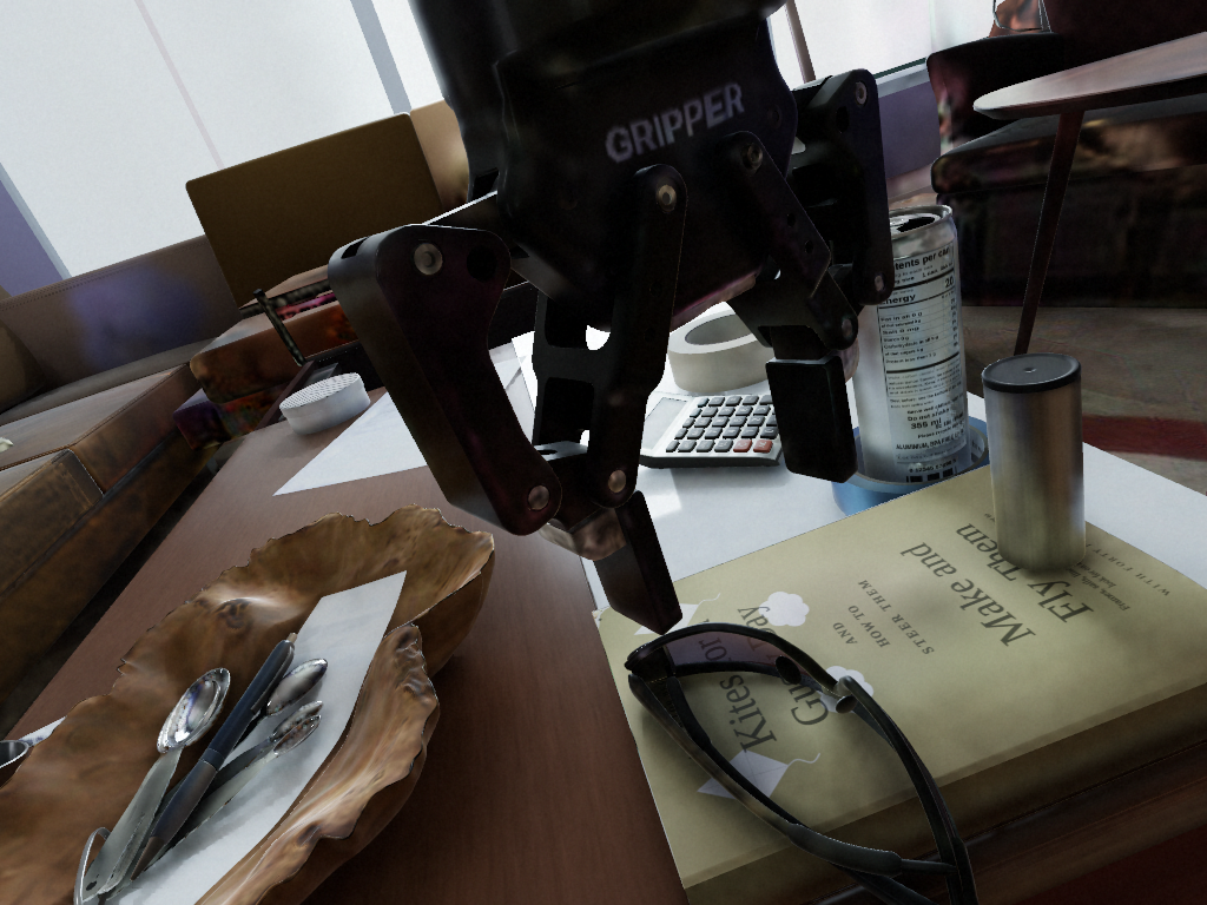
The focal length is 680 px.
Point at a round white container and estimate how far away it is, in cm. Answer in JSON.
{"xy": [360, 400], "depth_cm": 89.9}
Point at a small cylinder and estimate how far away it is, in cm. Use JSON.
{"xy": [1047, 425], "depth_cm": 24.3}
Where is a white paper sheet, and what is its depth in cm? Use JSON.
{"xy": [389, 444], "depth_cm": 74.7}
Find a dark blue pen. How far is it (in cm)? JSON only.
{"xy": [192, 781], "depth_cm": 31.1}
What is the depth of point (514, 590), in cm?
42.8
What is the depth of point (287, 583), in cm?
45.6
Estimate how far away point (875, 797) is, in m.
0.213
